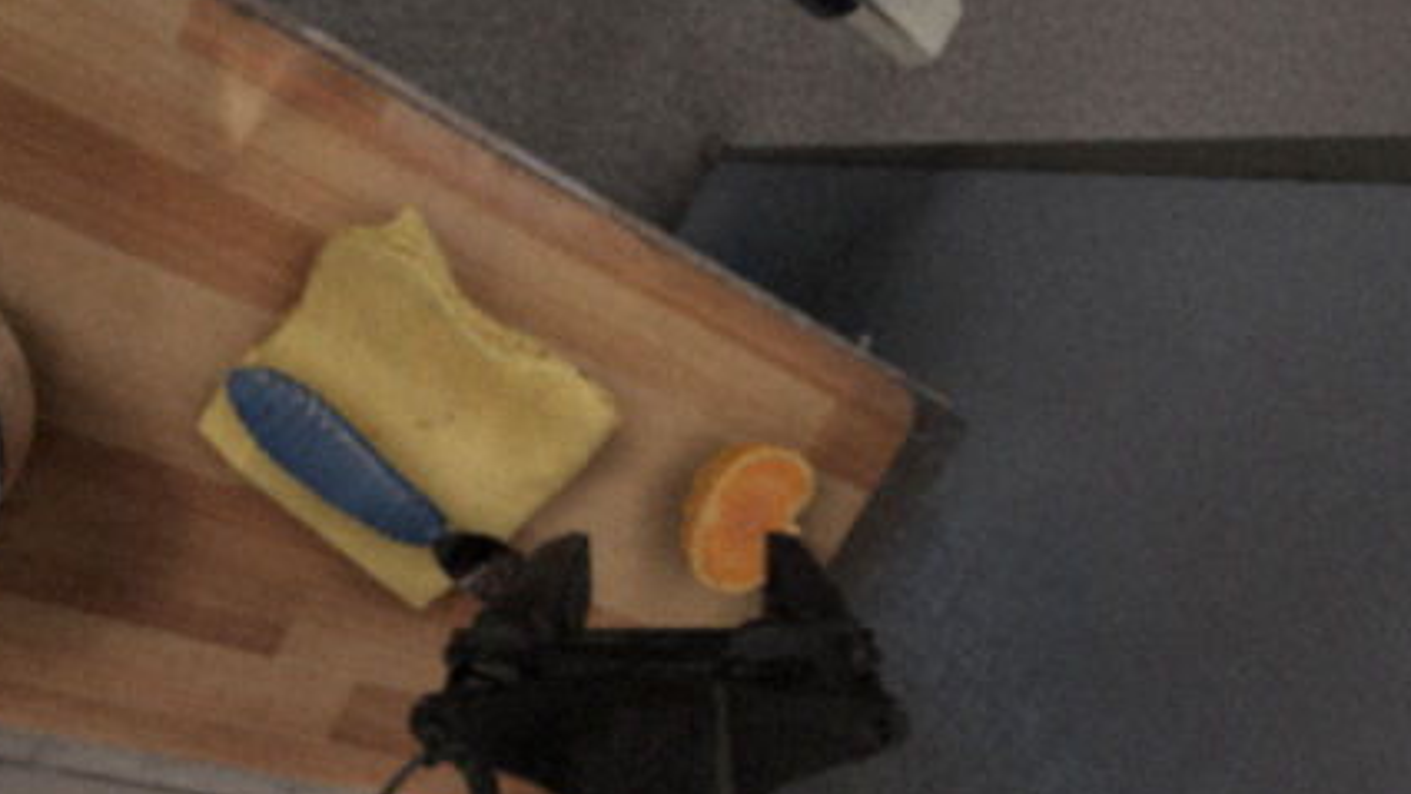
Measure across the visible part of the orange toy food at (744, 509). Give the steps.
Actual span ~ 6.1 cm
Opposite edges: (715, 590), (769, 442)
Span in pixels = sqrt((769 - 715)**2 + (590 - 442)**2) = 158 px
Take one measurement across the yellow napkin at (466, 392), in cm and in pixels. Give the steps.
Actual span ~ 10.7 cm
Opposite edges: (309, 276), (574, 472)
Span in pixels = sqrt((574 - 309)**2 + (472 - 276)**2) = 330 px
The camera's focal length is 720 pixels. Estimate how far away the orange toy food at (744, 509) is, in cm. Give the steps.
Depth = focal length * actual span / span in pixels = 720 * 6.1 / 158 = 27.8 cm
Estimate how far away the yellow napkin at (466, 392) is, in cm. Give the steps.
Depth = focal length * actual span / span in pixels = 720 * 10.7 / 330 = 23.3 cm
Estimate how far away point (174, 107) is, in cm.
20.8
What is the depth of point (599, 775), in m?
0.122
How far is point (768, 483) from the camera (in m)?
0.269
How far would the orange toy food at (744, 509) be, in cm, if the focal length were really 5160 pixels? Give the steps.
Depth = focal length * actual span / span in pixels = 5160 * 6.1 / 158 = 199.2 cm
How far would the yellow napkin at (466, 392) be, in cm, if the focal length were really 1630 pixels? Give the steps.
Depth = focal length * actual span / span in pixels = 1630 * 10.7 / 330 = 52.9 cm
